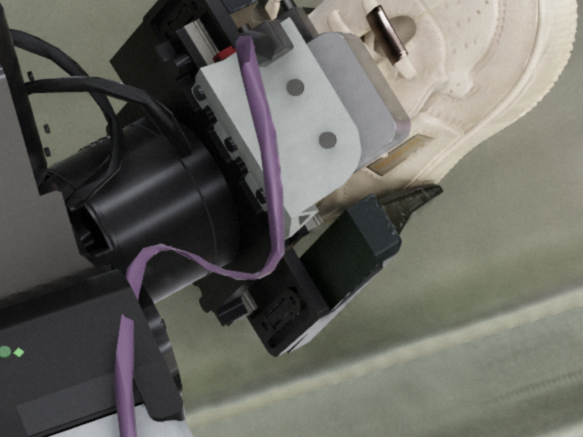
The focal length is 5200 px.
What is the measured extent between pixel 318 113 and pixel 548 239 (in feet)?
0.784

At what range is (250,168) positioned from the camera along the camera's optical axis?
171.3 centimetres

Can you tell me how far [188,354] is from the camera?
1.871m

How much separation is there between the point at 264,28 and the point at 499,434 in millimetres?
427

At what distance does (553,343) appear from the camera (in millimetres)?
2078

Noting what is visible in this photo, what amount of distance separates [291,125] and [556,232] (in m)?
0.241

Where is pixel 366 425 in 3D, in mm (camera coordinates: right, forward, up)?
(30, 2061, -82)

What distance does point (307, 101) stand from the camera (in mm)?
1673

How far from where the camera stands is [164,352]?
1648 mm

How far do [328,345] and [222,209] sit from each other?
149 millimetres

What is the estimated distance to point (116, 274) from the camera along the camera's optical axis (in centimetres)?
165.5

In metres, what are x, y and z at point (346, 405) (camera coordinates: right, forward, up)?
(0.022, 2.065, -0.074)

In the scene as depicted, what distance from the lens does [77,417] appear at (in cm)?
161.7

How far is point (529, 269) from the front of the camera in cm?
188.5

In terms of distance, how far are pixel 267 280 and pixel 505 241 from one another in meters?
0.138

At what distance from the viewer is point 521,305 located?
187.7cm

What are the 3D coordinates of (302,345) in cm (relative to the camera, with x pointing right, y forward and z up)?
(0.4, 180.9, -4.4)

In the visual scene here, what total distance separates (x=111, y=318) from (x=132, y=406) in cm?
3.7
